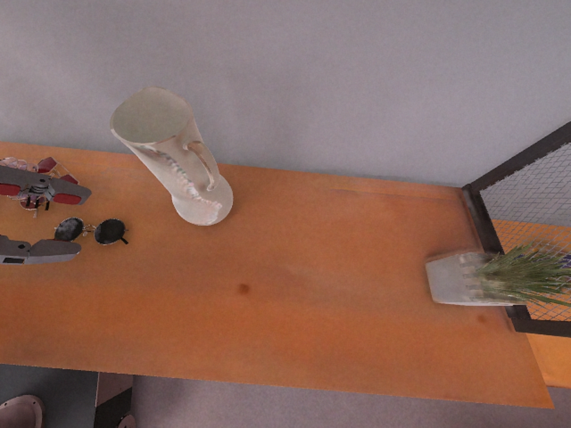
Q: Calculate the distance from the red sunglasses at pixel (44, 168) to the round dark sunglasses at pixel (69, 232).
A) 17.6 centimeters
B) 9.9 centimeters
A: A
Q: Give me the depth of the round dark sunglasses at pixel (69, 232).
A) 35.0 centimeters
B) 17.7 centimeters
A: A
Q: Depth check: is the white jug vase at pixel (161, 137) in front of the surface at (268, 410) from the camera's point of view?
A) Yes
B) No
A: A
